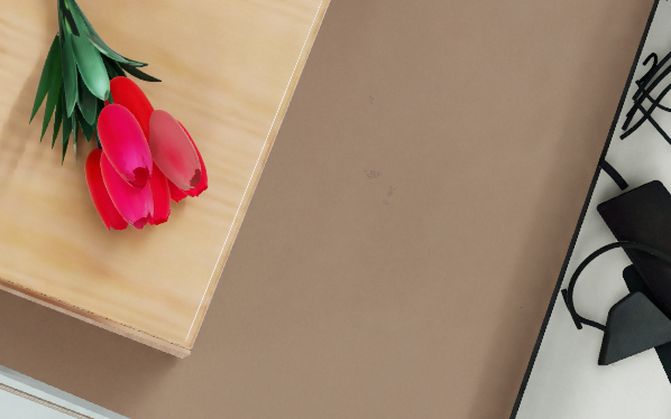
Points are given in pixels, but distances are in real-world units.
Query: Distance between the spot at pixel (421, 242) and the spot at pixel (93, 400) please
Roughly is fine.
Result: Approximately 0.4 metres.
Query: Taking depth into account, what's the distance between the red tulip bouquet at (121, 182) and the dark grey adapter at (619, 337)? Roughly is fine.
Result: roughly 0.7 metres
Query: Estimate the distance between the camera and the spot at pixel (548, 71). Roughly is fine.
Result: Around 1.3 metres.
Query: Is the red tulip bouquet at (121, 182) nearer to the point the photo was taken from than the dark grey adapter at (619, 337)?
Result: yes
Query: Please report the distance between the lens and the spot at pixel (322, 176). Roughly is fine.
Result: About 1.2 metres.
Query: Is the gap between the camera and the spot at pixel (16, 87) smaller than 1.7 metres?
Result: yes
